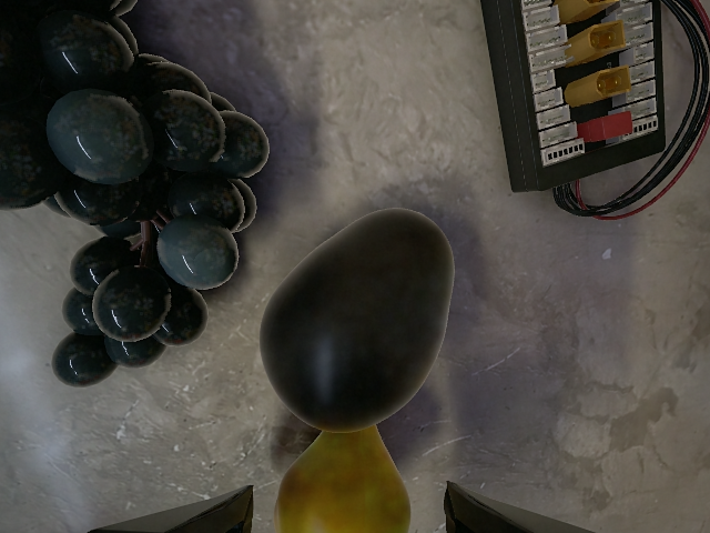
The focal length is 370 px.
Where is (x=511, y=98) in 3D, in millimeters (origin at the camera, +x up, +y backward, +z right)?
(66, -145, 61)

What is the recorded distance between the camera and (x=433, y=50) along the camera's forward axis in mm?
146

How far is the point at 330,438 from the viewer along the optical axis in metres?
0.15

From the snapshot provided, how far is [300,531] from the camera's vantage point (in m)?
0.13

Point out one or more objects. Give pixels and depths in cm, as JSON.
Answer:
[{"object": "black power board", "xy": [546, 71], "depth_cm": 13.8}]

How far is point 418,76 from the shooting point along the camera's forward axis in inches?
5.77

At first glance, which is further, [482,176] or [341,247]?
[482,176]

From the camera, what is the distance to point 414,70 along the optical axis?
146mm

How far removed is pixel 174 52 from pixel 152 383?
12.4 cm

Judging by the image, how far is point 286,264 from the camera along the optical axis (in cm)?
15.1

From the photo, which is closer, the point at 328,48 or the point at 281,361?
the point at 281,361

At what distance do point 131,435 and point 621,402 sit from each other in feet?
0.81

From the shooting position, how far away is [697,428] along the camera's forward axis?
0.742 feet

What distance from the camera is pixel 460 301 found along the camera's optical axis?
172mm

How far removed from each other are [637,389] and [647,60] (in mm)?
167

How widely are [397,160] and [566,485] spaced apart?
0.677 ft

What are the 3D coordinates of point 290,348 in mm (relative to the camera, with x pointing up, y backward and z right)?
(-24, -108, -19)

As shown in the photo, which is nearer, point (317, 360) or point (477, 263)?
point (317, 360)
